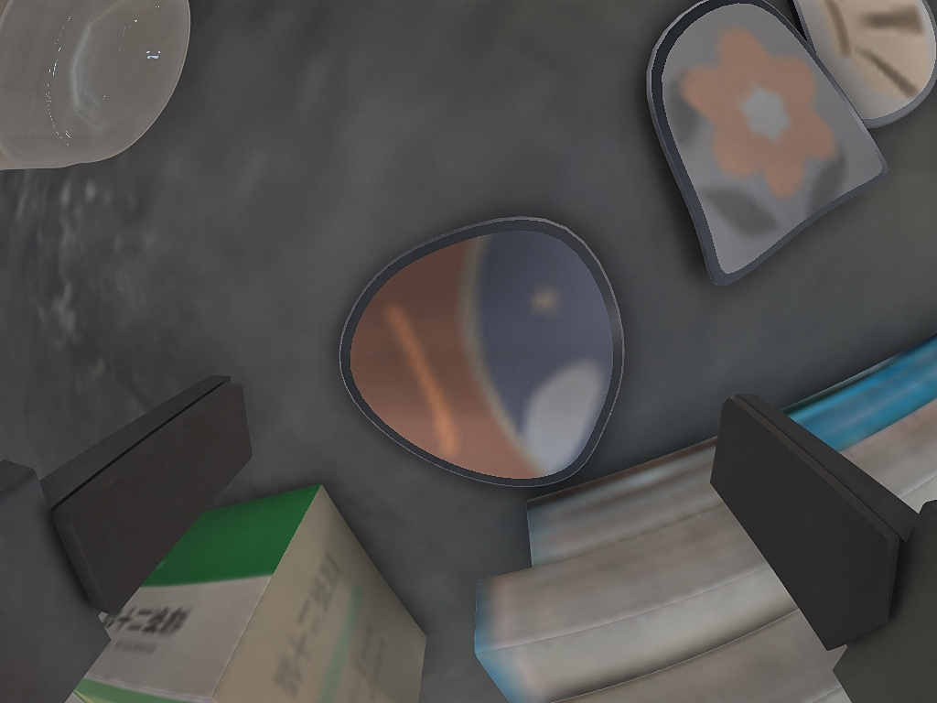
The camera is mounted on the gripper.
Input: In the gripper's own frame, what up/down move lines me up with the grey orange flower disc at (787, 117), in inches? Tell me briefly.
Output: Go 2.5 inches up.
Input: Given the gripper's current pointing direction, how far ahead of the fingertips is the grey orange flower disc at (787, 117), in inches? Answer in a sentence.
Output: The fingertips would come level with the grey orange flower disc at (787, 117) after a forward move of 1.3 inches.
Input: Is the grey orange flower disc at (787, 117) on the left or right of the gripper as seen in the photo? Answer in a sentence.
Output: Aligning the TCP with the grey orange flower disc at (787, 117) requires a shift to the right.
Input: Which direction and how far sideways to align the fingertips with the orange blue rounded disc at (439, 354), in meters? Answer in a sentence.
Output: The lateral shift required before the jaws line up with the orange blue rounded disc at (439, 354) is 0.011 meters left.
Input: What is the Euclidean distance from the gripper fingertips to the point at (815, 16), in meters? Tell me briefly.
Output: The point at (815, 16) sits 0.134 meters from the gripper's fingertips.
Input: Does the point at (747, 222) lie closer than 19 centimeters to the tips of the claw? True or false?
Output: true
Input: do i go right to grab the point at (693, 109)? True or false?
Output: true
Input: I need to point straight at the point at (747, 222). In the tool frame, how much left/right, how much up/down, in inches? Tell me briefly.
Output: Go 2.4 inches right and 1.4 inches up.
